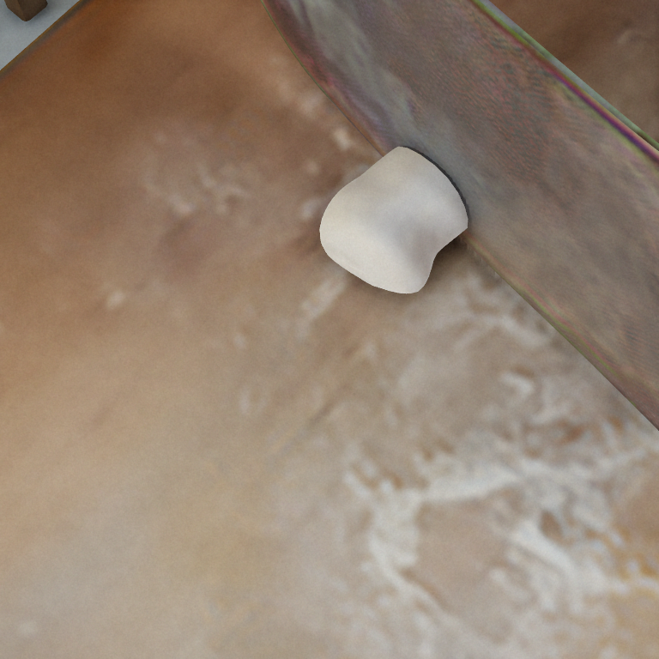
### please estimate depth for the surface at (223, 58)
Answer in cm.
33.9 cm

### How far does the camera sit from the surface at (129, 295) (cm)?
31.5 cm

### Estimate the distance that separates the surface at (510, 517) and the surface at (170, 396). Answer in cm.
8.5 cm

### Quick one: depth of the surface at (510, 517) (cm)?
29.2 cm

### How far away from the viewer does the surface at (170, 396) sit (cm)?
30.5 cm

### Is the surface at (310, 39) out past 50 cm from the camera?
no

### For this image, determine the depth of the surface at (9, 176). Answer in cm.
32.8 cm

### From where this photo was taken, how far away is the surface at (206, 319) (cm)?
31.2 cm

